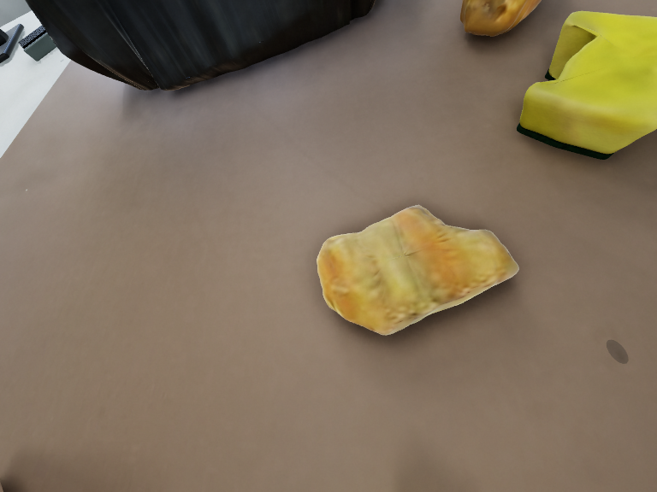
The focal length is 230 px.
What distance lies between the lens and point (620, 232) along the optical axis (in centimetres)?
10.7

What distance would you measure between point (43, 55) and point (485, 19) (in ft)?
2.791

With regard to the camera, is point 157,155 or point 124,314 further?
point 157,155

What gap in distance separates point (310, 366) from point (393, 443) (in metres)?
0.048

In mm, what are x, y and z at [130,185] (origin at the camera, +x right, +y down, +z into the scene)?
(-193, -59, 223)

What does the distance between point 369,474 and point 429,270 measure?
0.292 ft

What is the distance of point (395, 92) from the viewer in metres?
0.181

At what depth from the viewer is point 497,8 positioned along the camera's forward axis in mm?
154

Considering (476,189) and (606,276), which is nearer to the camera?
(606,276)

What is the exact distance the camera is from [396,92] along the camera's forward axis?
18.0cm

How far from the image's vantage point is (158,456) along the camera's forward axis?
0.120 meters

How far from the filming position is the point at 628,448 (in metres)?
0.081

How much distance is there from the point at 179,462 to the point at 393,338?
126 millimetres

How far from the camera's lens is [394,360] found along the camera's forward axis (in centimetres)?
11.0

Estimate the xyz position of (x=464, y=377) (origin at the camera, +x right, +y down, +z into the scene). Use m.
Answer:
(0.060, 0.058, 0.100)

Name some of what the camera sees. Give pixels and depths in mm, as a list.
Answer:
- yellow block (612, 60): 112 mm

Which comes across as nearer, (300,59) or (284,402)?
(284,402)

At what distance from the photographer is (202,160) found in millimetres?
210
